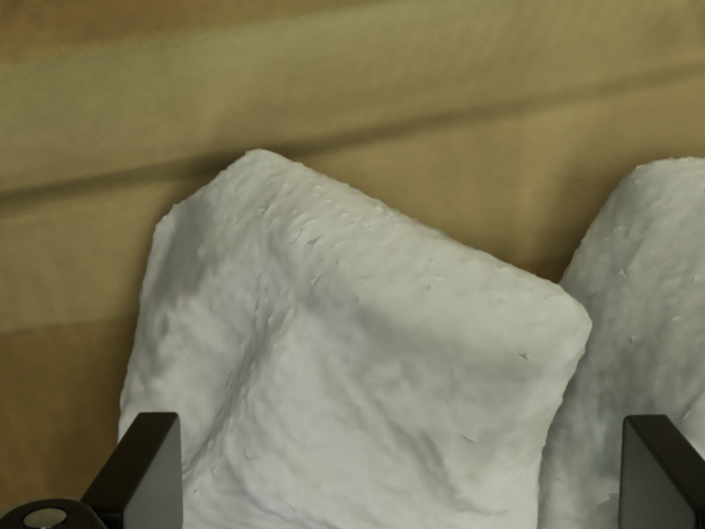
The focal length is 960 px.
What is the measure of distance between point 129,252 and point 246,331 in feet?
0.151

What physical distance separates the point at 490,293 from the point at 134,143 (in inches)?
3.94

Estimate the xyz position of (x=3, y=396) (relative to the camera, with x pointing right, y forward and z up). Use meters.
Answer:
(-0.090, 0.249, -0.034)

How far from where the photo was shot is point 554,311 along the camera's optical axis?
7.01 inches

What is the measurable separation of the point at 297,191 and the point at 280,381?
1.55 inches

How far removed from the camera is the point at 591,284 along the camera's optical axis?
0.687ft

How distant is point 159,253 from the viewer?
0.752 ft

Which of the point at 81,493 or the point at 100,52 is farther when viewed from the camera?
the point at 81,493

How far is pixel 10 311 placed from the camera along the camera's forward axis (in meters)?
0.243

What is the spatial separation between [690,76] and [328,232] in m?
0.098

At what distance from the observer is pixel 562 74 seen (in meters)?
0.225

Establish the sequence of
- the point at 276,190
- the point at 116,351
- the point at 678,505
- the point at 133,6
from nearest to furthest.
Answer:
the point at 678,505 → the point at 276,190 → the point at 133,6 → the point at 116,351

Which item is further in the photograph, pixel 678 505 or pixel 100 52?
pixel 100 52

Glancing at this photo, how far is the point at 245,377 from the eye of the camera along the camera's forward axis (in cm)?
20.7

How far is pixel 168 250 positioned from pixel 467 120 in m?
0.077

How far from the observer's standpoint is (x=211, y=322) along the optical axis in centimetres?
21.2

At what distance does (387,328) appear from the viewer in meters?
0.181

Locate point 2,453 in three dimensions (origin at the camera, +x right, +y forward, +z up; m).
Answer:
(-0.092, 0.253, -0.050)

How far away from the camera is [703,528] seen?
121mm

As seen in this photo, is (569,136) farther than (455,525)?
Yes

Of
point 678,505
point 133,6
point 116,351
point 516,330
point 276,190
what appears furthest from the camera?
point 116,351

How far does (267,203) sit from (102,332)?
0.068 m

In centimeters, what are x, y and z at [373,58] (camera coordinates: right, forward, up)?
(0.5, 22.4, 4.8)
